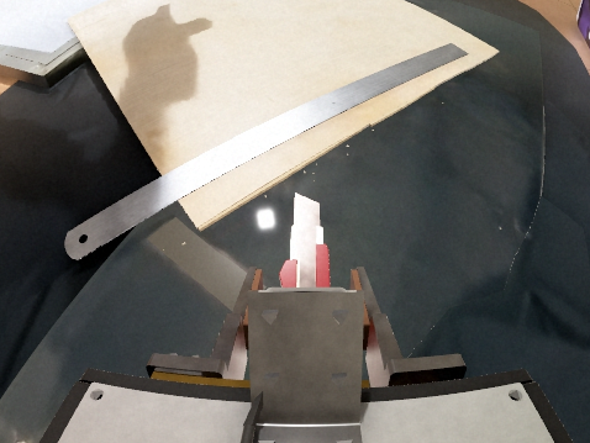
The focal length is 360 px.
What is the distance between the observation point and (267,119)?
0.286 metres

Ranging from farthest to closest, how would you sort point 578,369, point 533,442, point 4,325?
1. point 4,325
2. point 578,369
3. point 533,442

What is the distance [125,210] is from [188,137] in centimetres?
7.8

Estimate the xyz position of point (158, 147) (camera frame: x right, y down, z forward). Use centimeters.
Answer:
(-10.8, -5.7, 26.8)

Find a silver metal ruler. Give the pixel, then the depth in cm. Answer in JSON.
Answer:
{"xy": [122, 211], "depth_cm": 23.4}

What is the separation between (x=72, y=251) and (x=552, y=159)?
39.8cm

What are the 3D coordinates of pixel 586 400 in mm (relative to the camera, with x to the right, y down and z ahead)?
(169, 108, 147)

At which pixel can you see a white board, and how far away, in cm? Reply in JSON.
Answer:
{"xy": [25, 30], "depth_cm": 46.5}

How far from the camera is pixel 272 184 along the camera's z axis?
0.818ft

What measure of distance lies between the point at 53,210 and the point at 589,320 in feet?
1.338

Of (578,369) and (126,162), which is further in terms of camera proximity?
(126,162)

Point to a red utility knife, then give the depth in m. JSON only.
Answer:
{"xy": [306, 262], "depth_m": 0.209}

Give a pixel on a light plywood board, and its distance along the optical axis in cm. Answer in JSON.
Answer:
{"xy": [254, 63], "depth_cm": 33.1}

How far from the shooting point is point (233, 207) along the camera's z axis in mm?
239

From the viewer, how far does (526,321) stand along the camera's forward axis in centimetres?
18.2

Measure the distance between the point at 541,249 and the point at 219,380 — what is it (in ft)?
0.729

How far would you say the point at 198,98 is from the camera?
11.86 inches

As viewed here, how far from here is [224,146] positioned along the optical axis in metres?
0.267

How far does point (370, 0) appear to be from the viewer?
16.76 inches

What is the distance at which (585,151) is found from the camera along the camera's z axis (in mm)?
278

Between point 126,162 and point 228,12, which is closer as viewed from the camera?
point 126,162
